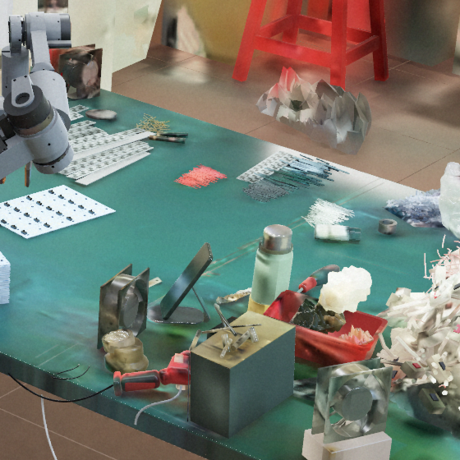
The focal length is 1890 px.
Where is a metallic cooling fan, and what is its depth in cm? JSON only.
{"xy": [132, 293], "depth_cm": 338.2}
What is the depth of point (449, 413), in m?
3.218
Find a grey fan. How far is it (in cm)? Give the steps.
Location: (364, 381)
Endpoints: (348, 439), (356, 361)
Apparent size = sqrt((356 - 348)^2 + (439 - 361)^2) = 78 px
Real size ≈ 12.8 cm
Distance = focal length * real size / apparent size = 1890 * 12.8 / 78 = 310.2 cm
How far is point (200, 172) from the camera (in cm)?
415.3
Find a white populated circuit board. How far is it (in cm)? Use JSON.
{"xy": [71, 212], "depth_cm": 390.3}
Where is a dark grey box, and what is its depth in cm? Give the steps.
Location: (241, 364)
Endpoints: (239, 431), (243, 314)
Apparent size = sqrt((243 - 239)^2 + (431 - 314)^2) = 117 px
Real size ≈ 20.8 cm
Distance = focal length * real size / apparent size = 1890 * 20.8 / 117 = 336.0 cm
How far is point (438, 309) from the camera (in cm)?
336.5
